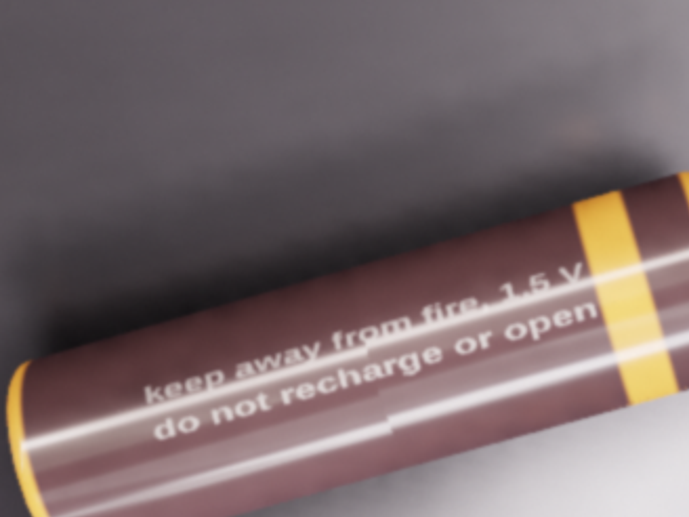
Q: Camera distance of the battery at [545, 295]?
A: Approximately 124 millimeters.
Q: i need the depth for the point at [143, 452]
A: Around 127 millimeters.
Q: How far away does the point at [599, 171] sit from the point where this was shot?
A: It's roughly 134 millimeters from the lens.
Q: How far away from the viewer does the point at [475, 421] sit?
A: About 126 millimeters from the camera.
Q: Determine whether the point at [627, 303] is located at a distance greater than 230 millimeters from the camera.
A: no
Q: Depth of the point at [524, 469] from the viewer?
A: Depth: 144 millimeters.
